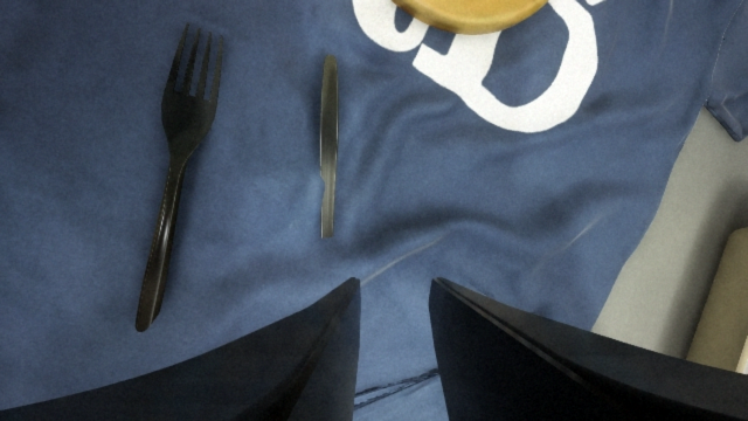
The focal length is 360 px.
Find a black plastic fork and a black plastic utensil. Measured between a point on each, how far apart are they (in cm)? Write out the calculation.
Black plastic fork: pixel (189, 130), depth ≈ 17.3 cm
Black plastic utensil: pixel (333, 126), depth ≈ 18.9 cm
Offset across the image ≈ 6.8 cm
Depth offset = 18.9 - 17.3 = 1.6 cm
Total distance = sqrt(offset across the image^2 + depth offset^2) = sqrt(6.8^2 + 1.6^2) = 7.0 cm
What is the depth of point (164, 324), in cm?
17.9
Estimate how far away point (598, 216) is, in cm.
25.9
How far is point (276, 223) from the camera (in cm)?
19.6
